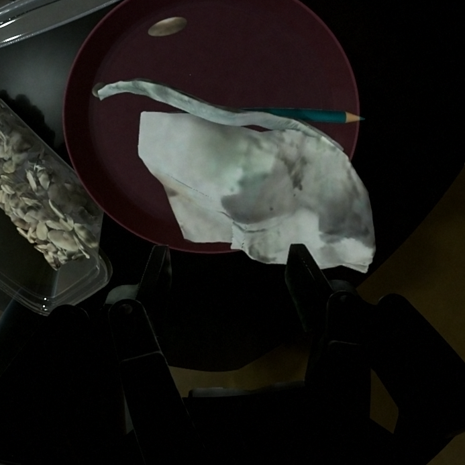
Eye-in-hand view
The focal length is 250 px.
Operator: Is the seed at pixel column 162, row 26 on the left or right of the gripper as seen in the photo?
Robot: Left
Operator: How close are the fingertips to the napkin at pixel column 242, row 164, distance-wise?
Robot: 4.7 centimeters
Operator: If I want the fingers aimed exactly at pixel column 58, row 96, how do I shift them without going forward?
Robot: Left 11.1 centimeters; up 8.3 centimeters
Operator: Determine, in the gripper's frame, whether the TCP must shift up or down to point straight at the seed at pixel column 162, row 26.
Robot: Up
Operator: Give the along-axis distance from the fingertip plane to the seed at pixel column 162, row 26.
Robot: 4.6 centimeters
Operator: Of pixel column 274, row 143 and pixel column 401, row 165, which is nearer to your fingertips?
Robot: Pixel column 274, row 143
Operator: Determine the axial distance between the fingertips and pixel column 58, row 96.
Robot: 5.9 centimeters
